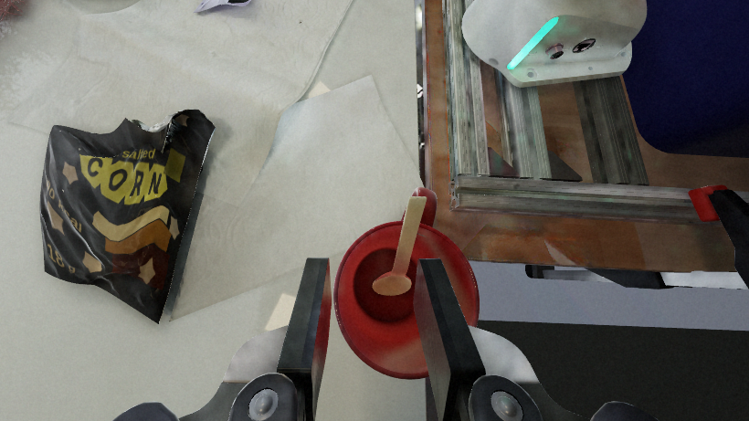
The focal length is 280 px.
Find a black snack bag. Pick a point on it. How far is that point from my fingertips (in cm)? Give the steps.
Where the fingertips would meet: pixel (373, 279), depth ≈ 9.6 cm
Black snack bag: pixel (120, 242), depth ≈ 24.6 cm
Ahead = object depth - fingertip depth = 24.6 - 9.6 = 15.0 cm
Right of the fingertips ≈ -21.5 cm
Down from the fingertips ≈ 2.3 cm
Straight-line distance = √(ahead² + right² + down²) = √(15.0² + (-21.5)² + 2.3²) = 26.3 cm
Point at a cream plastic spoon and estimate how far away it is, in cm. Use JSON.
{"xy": [407, 236], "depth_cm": 18.4}
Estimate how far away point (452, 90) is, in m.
0.38
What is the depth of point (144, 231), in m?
0.25
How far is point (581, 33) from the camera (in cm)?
31.9
